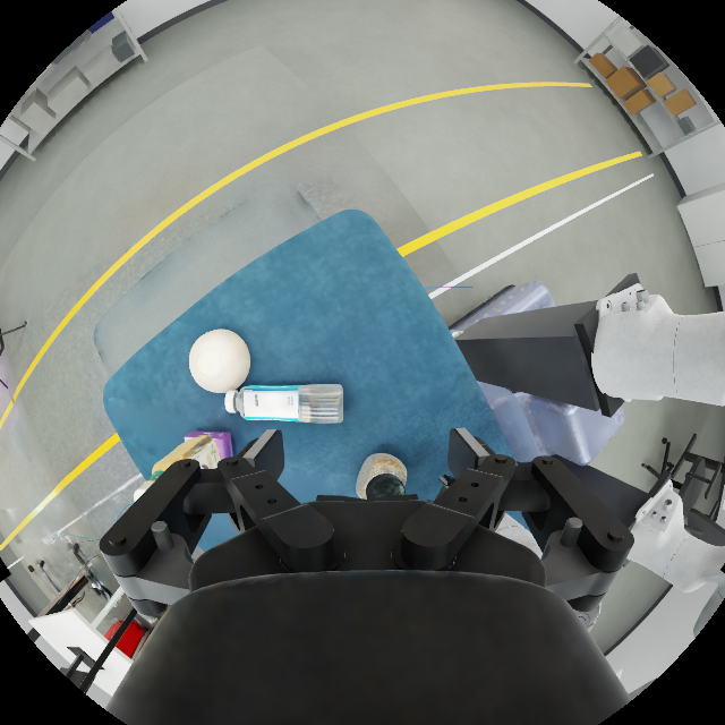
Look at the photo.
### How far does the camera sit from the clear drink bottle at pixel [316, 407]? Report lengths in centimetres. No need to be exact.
46 centimetres

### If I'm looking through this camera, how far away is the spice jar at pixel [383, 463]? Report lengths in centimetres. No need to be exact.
47 centimetres

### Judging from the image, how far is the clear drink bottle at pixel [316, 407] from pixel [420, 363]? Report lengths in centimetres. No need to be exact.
20 centimetres

